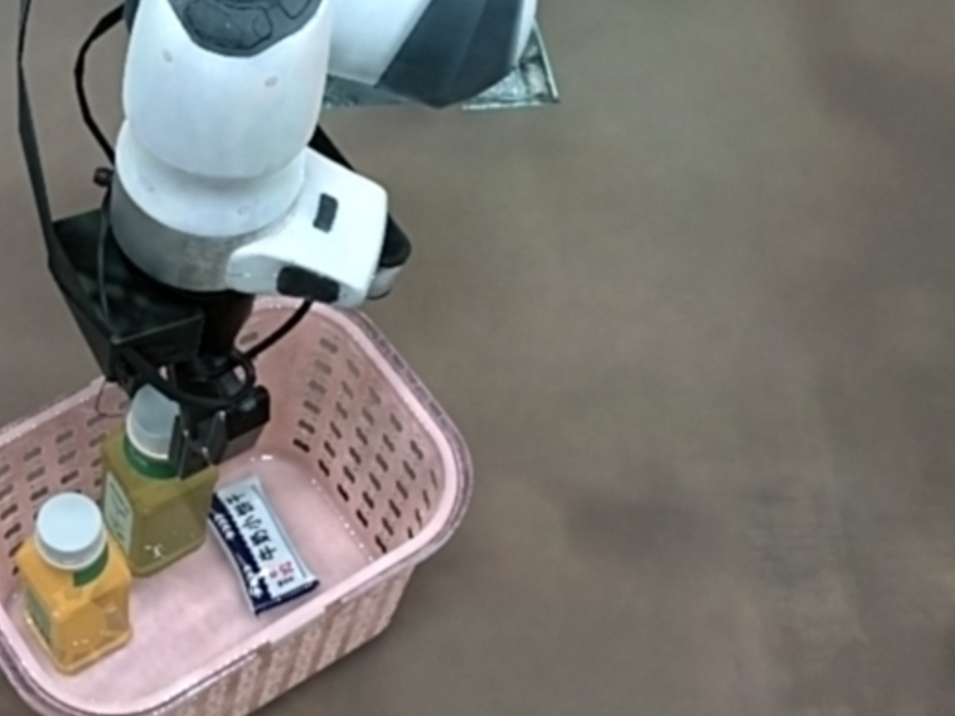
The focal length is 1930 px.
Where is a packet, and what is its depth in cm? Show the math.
Position in the image: (256, 532)
Opposite edges: (231, 486), (288, 601)
Size in pixels = sqrt((288 - 231)^2 + (601 - 486)^2) = 128 px
Physical size ≈ 8.8 cm
Distance = focal length * physical size / size in pixels = 1930 * 8.8 / 128 = 132.7 cm
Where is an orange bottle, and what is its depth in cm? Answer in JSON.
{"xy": [69, 626], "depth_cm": 117.0}
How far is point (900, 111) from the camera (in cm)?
150.3
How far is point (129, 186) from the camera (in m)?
0.880
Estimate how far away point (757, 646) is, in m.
1.256
